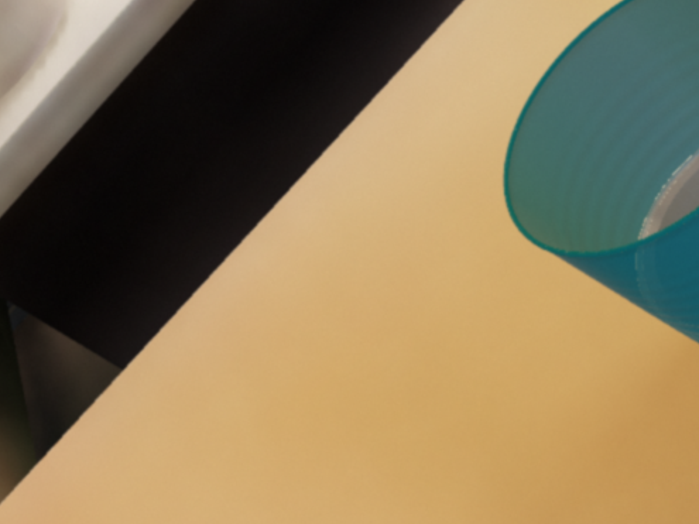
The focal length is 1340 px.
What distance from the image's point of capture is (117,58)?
825mm

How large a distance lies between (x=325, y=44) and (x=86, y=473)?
1.591ft

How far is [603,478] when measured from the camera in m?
0.35

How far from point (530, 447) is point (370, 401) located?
7.6cm

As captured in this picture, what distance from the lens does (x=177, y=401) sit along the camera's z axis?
0.52 meters

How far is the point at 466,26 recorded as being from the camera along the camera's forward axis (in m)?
0.52

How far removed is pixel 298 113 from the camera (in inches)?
38.34

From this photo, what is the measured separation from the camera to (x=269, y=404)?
47.7cm

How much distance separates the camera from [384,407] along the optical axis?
1.413 ft

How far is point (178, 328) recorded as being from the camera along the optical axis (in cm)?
55.1

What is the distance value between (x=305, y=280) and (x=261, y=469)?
0.08 meters

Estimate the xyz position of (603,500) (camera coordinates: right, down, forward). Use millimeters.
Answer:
(67, 62, 347)

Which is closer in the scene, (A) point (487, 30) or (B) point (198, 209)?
(A) point (487, 30)

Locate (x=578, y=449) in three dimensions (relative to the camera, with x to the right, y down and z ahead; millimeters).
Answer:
(62, 51, 362)

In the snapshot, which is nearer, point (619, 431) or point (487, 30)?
point (619, 431)

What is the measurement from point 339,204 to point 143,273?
0.51 meters

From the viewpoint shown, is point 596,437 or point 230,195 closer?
point 596,437

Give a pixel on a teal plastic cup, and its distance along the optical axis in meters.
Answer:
[658, 103], 0.328 meters
